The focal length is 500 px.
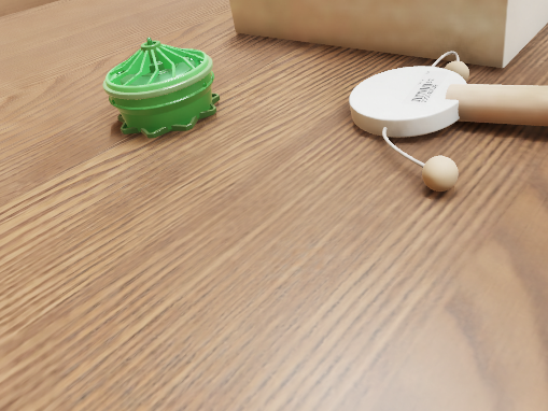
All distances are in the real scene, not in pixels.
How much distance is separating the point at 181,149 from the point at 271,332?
110 mm

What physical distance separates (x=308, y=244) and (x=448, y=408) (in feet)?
0.20

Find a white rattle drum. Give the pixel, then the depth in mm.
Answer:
[413, 88], 207 mm

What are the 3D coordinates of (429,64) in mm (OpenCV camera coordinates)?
(83, -76, 255)

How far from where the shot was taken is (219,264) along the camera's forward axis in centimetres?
15.7

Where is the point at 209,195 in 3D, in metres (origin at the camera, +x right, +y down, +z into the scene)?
(-0.023, -0.005, 0.187)

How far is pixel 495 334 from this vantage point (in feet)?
0.40

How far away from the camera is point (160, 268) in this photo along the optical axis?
16.0 centimetres

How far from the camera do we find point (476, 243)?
0.14m

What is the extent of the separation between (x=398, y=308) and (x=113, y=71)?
0.17 meters

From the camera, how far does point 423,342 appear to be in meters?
0.12

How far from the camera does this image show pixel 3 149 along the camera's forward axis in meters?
0.25

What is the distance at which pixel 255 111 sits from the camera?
23.9cm

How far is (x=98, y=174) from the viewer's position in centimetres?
21.2
